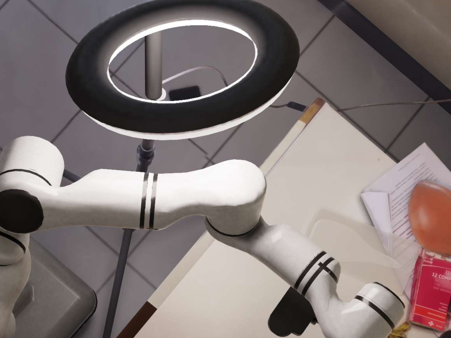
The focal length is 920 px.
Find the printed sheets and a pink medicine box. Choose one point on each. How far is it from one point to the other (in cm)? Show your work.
Printed sheets: pixel (391, 208), depth ~ 160.2 cm
Pink medicine box: pixel (433, 307), depth ~ 155.8 cm
Difference in the image plane ~ 18.0 cm
Depth difference = 160.2 - 155.8 = 4.4 cm
Total distance = sqrt(difference in the image plane**2 + depth difference**2) = sqrt(18.0**2 + 4.4**2) = 18.5 cm
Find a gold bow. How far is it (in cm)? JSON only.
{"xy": [392, 335], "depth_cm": 155.0}
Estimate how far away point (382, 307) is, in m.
1.03
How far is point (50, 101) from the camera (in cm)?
253.2
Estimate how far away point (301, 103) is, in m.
2.60
